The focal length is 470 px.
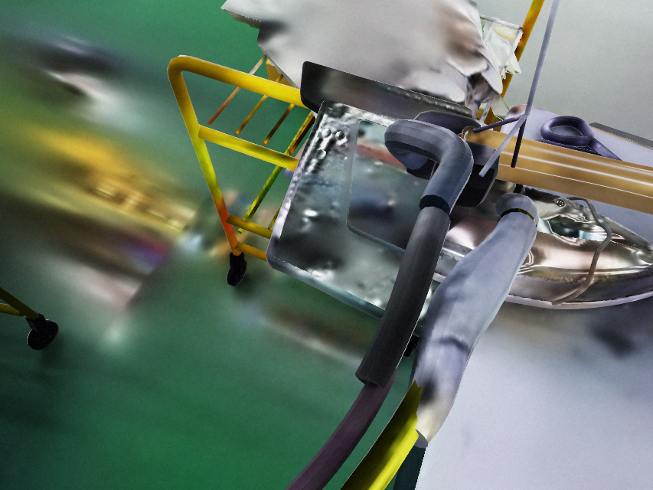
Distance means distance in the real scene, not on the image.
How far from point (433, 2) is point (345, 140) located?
0.563 metres

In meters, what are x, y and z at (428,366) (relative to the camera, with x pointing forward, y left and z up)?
(0.194, -0.042, -0.050)

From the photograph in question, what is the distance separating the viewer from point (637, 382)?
0.355 m

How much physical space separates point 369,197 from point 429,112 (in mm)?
110

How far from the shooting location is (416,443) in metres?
0.185

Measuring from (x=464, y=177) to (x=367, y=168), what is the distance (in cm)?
20.9

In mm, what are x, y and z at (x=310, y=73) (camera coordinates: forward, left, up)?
(539, 18, 195)

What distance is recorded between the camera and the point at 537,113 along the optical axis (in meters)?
0.496

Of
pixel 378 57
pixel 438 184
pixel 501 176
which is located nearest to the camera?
pixel 438 184

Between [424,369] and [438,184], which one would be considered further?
[438,184]

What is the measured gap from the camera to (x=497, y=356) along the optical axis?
0.365 m

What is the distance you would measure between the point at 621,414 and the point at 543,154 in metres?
0.202

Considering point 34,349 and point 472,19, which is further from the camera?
point 34,349

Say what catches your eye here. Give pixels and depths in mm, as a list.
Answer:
- grey steam hose [475,282]: 224 mm

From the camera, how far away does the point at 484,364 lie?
36.2cm

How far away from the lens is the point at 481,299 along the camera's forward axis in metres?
0.217

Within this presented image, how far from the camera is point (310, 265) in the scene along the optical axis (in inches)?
15.94

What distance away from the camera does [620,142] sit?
0.476 m
